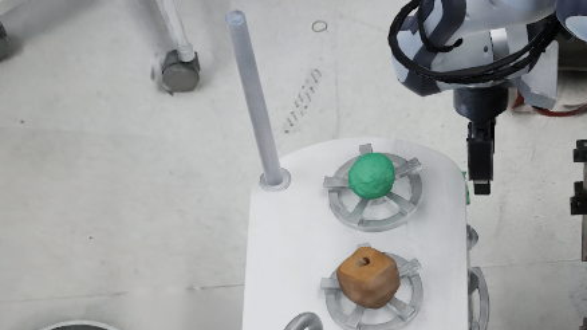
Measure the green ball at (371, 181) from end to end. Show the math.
True size ≈ 6.5 cm
Edge pixels: (371, 151), (371, 199)
Size in pixels = 199 - 151 = 48 px
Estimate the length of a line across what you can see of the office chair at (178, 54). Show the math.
True size ≈ 15.4 cm
Edge pixels: (176, 4), (181, 92)
Size in pixels = sqrt((181 - 176)^2 + (92 - 4)^2) = 88 px
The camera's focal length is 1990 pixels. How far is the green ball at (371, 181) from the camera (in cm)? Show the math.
Depth = focal length * true size / size in pixels = 1990 * 6.5 / 48 = 269.5 cm
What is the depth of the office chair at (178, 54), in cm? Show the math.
Depth = focal length * true size / size in pixels = 1990 * 15.4 / 88 = 348.2 cm
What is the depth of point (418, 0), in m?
2.350
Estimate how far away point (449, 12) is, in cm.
225.9
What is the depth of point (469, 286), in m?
2.711
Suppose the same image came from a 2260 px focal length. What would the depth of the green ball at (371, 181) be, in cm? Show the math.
Depth = focal length * true size / size in pixels = 2260 * 6.5 / 48 = 306.0 cm
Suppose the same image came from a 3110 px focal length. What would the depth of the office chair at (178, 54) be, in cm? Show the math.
Depth = focal length * true size / size in pixels = 3110 * 15.4 / 88 = 544.2 cm
